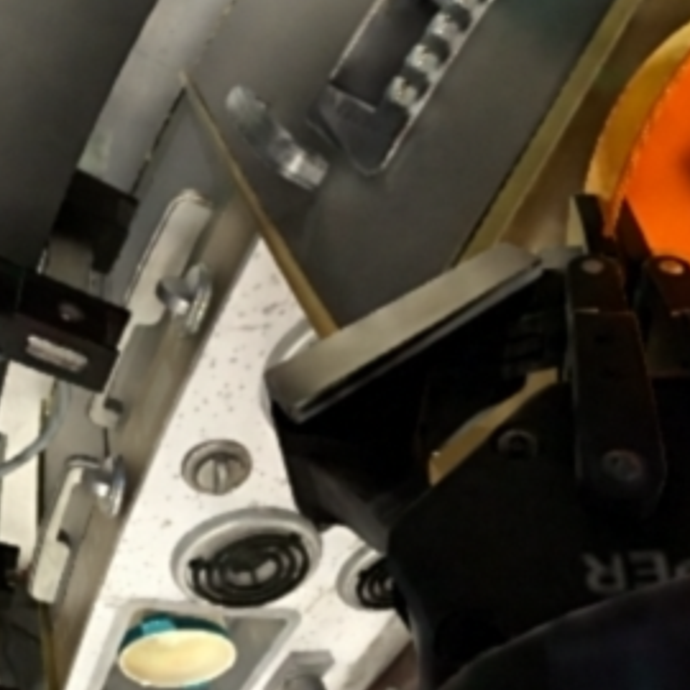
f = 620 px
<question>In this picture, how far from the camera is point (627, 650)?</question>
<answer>4.0 centimetres.</answer>
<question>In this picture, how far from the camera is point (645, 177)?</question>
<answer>16.9 centimetres.</answer>
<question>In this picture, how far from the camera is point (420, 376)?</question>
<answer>9.8 centimetres.</answer>
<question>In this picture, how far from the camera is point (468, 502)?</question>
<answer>7.9 centimetres.</answer>
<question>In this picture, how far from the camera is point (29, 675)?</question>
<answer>104.7 centimetres.</answer>
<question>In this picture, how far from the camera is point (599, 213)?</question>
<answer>13.9 centimetres.</answer>
